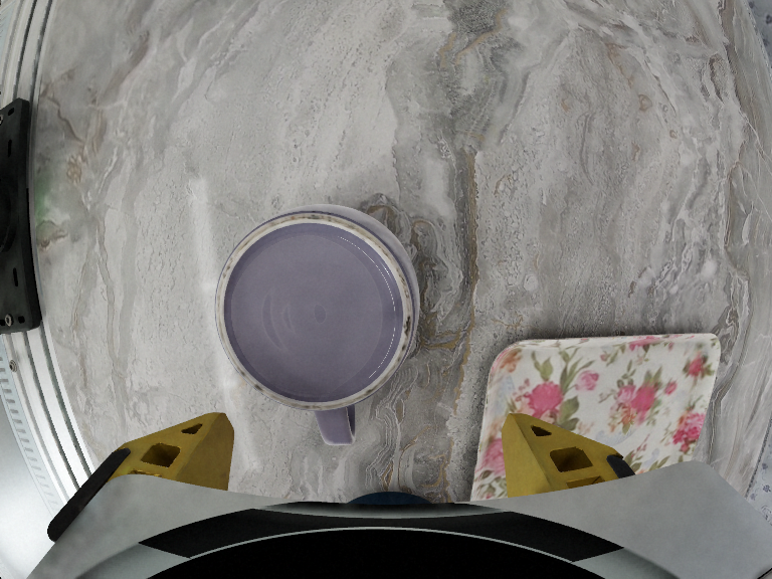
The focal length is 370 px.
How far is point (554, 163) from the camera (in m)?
0.209
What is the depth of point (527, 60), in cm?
19.9
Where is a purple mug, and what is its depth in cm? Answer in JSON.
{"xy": [350, 283], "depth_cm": 13.2}
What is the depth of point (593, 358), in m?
0.223
